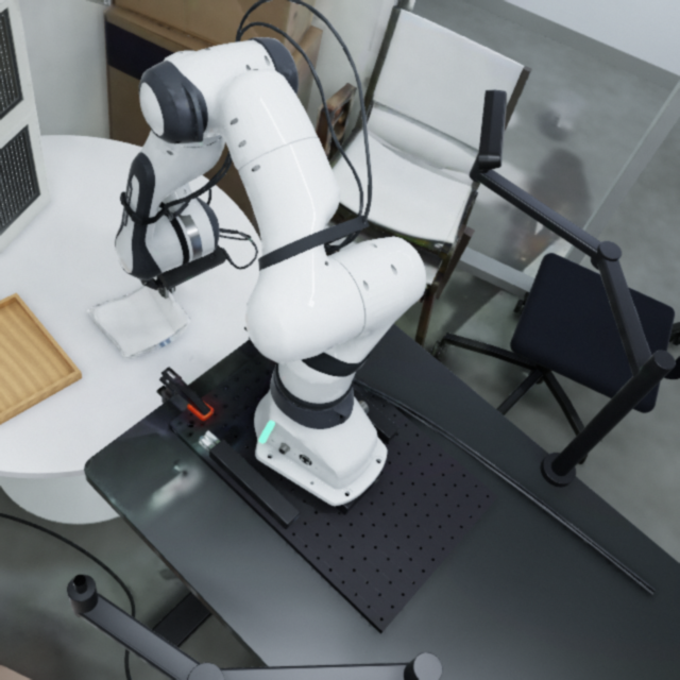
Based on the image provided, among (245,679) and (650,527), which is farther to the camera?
(650,527)

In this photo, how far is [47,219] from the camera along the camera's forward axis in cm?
179.1

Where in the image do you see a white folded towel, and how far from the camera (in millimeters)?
[130,330], 1639 millimeters

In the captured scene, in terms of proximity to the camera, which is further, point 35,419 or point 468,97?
point 468,97

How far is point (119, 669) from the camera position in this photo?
197.5cm

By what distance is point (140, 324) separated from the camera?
1.655 metres

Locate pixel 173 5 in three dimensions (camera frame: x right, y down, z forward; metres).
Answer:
(-0.461, -0.926, 2.175)

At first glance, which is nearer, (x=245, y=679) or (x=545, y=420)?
(x=245, y=679)

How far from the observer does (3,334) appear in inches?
62.82

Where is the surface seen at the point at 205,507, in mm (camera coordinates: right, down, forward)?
(-208, 259, 1214)

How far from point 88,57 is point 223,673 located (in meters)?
1.995

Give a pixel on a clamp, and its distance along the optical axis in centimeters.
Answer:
(170,385), 128.7 centimeters

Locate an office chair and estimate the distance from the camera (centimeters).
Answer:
(570, 291), 237.2 centimeters

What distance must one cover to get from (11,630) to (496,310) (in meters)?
1.873

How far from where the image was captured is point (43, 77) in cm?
213.7

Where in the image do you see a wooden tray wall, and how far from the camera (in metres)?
(75, 368), 1.564 metres

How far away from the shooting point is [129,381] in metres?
1.597

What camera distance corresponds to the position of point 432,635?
117.0 cm

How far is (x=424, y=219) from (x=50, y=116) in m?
1.114

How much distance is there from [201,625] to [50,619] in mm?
388

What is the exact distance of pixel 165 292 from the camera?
5.369 feet
